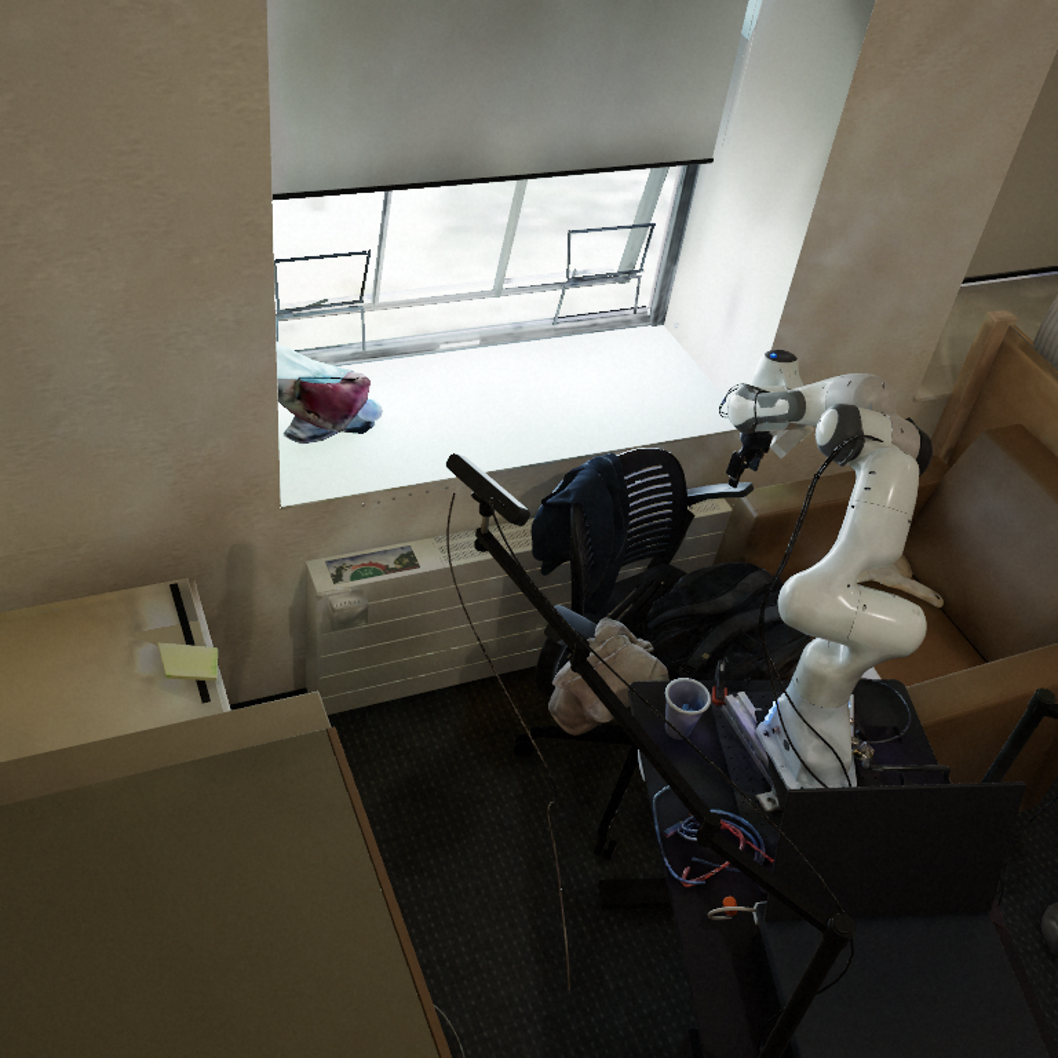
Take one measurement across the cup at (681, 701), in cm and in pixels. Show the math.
True size ≈ 8.1 cm
Opposite edges: (665, 691), (701, 715)
Apparent size = √((701 − 665)² + (715 − 691)²) = 43 px
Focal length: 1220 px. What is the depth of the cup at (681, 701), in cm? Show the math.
Depth = focal length × true size ÷ apparent size = 1220 × 8.1 ÷ 43 = 229.8 cm
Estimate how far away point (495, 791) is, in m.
3.101
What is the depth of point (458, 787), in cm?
310.7
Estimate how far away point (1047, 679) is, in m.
2.705
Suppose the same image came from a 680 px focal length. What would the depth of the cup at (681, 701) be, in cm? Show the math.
Depth = focal length × true size ÷ apparent size = 680 × 8.1 ÷ 43 = 128.1 cm
